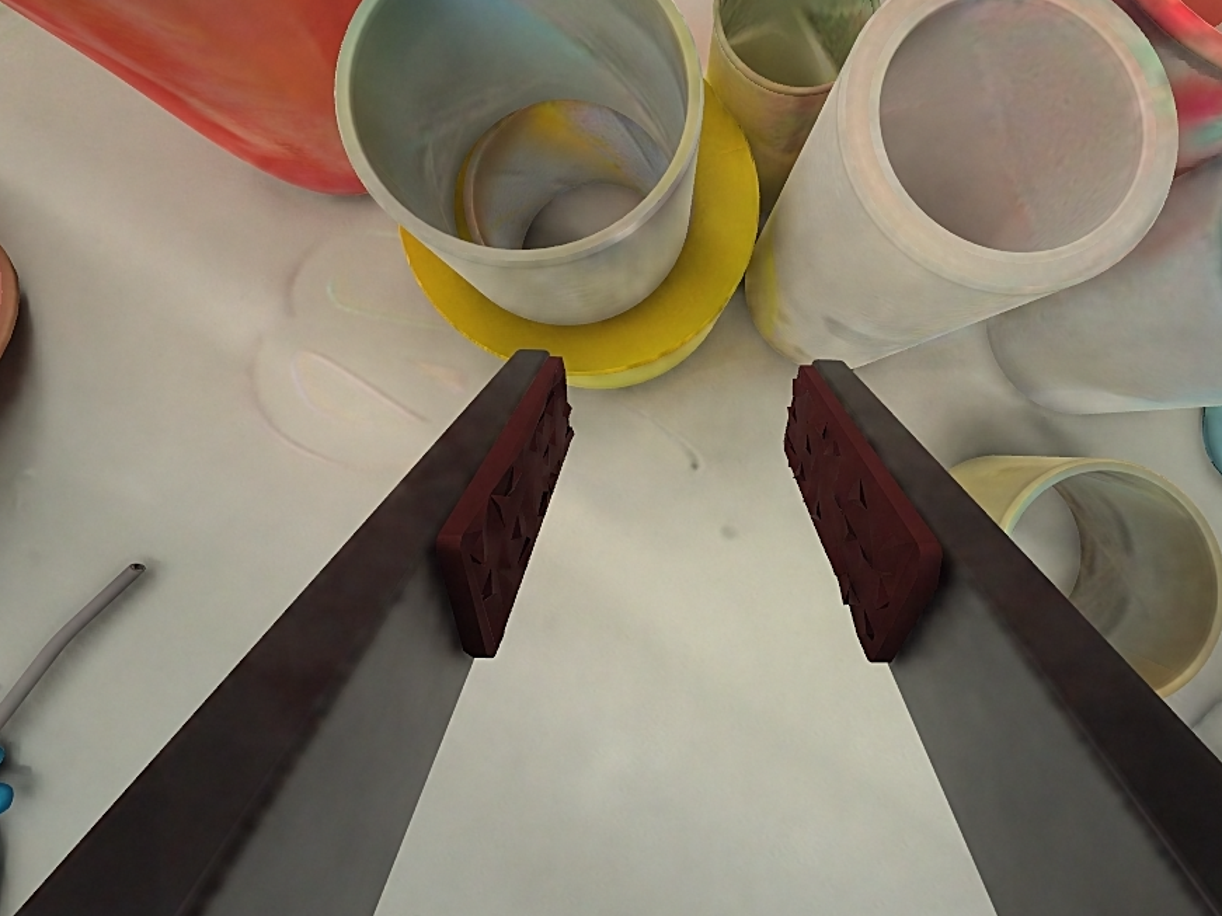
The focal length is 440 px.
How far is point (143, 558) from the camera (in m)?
0.20
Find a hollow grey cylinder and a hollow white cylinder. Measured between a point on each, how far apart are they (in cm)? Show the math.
Hollow grey cylinder: pixel (423, 55), depth ≈ 12.5 cm
Hollow white cylinder: pixel (985, 135), depth ≈ 14.7 cm
Offset in the image plane ≈ 17.8 cm
Depth offset = 14.7 − 12.5 = 2.2 cm
Straight-line distance = √(offset in the image plane² + depth offset²) = √(17.8² + 2.2²) = 17.9 cm
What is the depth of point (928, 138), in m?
0.16
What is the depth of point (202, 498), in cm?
20.4
